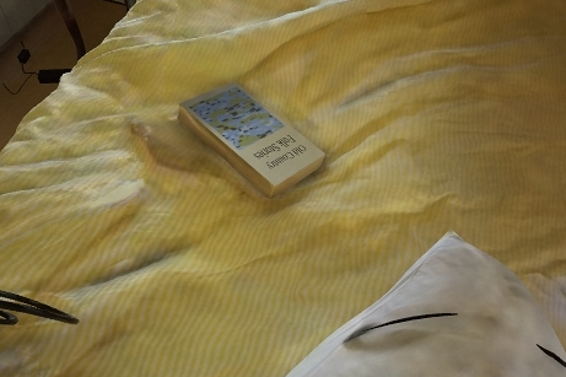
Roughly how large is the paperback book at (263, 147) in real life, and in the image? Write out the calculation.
True size ≈ 20.4 cm
Endpoints: (202, 93), (300, 179)
Size in the image = √((300 - 202)² + (179 - 93)²) = 130 px
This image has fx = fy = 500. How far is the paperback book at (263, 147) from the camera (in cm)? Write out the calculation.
Depth = focal length · true size / size in the image = 500 · 20.4 / 130 = 78.5 cm
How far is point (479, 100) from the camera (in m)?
0.796
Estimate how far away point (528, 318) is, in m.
0.433
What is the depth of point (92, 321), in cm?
53.5
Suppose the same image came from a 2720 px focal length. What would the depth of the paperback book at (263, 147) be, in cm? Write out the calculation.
Depth = focal length · true size / size in the image = 2720 · 20.4 / 130 = 426.8 cm
